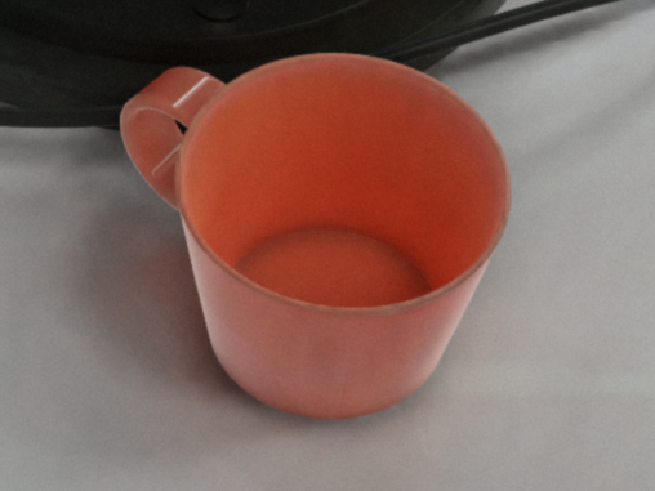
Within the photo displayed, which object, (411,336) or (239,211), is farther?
(239,211)

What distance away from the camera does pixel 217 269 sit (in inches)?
19.82

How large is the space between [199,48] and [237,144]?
3.6cm

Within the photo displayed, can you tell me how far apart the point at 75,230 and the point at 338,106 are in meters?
0.057

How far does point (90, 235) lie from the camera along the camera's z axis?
0.558 meters

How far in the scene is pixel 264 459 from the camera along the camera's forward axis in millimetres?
529

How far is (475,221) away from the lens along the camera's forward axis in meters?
0.532

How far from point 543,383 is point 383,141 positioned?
0.053 metres

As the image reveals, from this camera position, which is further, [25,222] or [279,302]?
[25,222]

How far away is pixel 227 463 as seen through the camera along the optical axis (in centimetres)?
52.8

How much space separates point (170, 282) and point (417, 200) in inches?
1.90

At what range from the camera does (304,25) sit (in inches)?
22.38

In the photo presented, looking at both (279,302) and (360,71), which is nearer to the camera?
(279,302)

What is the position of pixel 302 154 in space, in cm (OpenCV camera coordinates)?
(-0.5, -1.7, 54.6)

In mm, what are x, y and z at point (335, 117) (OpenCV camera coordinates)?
(2, -23, 541)

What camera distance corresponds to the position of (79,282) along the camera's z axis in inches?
21.68

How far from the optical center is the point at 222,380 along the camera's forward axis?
1.768 ft

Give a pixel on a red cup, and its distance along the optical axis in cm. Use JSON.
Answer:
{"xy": [298, 232], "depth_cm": 55.9}
